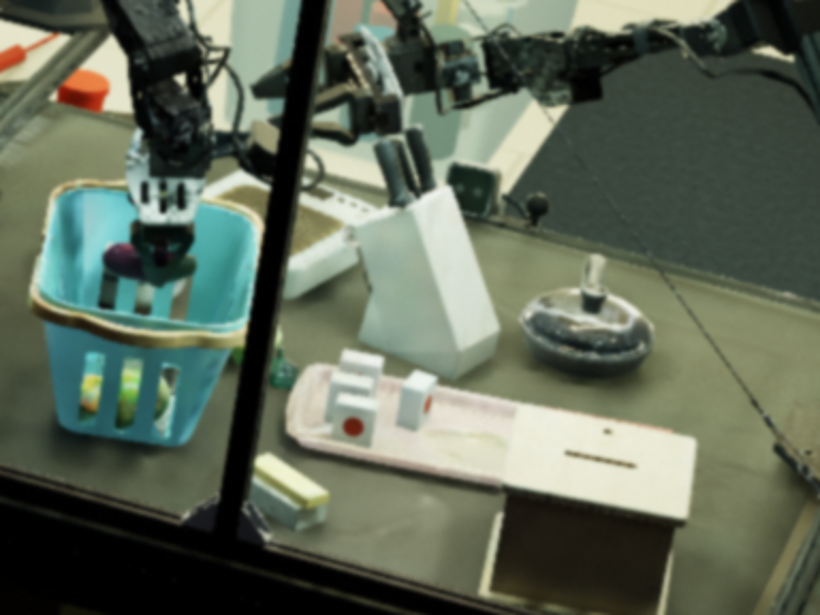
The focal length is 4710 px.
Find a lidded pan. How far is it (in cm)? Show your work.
Location: (601, 321)
Edges: (523, 320), (647, 320)
Apparent size = 647 - 523 = 124 px
True size ≈ 11.0 cm
Distance from the camera = focal length · true size / apparent size = 4710 · 11.0 / 124 = 417.8 cm
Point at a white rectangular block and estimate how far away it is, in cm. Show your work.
Location: (415, 398)
Edges: (410, 431), (421, 371)
Apparent size = √((421 - 410)² + (431 - 371)²) = 61 px
True size ≈ 5.1 cm
Distance from the camera = focal length · true size / apparent size = 4710 · 5.1 / 61 = 393.8 cm
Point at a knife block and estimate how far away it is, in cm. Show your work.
Location: (455, 329)
Edges: (365, 311), (480, 272)
Apparent size = √((480 - 365)² + (311 - 272)²) = 121 px
True size ≈ 10.6 cm
Distance from the camera = focal length · true size / apparent size = 4710 · 10.6 / 121 = 412.6 cm
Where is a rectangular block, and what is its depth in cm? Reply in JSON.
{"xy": [274, 475], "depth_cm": 379.3}
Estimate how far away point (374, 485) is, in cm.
387.3
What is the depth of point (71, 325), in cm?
378.8
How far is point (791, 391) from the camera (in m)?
4.156
